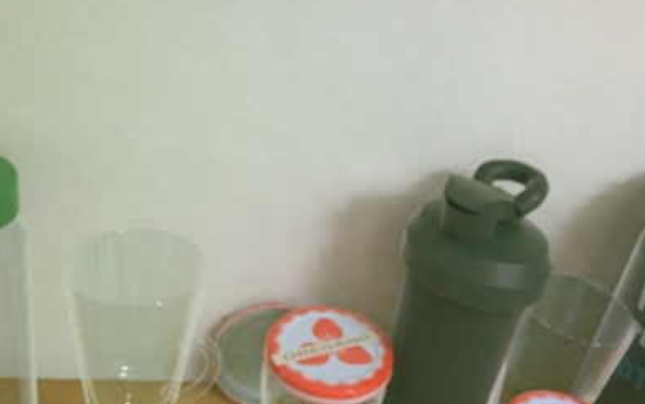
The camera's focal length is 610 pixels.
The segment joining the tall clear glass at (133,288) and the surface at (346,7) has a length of 21.7 cm.
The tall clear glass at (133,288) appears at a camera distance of 39.7 cm.
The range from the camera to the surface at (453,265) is 33.6 cm.
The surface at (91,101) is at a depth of 36.7 cm.
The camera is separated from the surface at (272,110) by 37.9 cm.
